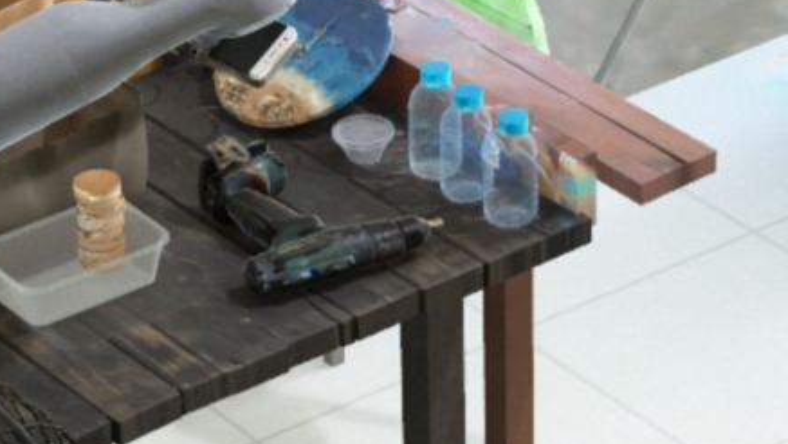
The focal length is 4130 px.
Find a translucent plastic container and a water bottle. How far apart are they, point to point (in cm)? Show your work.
Translucent plastic container: at (24, 277), depth ~ 418.0 cm
Water bottle: at (516, 154), depth ~ 416.2 cm
Gap across the image ~ 51.1 cm
Depth gap = 418.0 - 416.2 = 1.8 cm
Total distance = sqrt(gap across the image**2 + depth gap**2) = sqrt(51.1**2 + 1.8**2) = 51.1 cm
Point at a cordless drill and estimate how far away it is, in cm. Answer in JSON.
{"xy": [330, 251], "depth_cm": 412.0}
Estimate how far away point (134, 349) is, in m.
4.06
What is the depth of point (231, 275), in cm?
417.0
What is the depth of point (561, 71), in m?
4.46
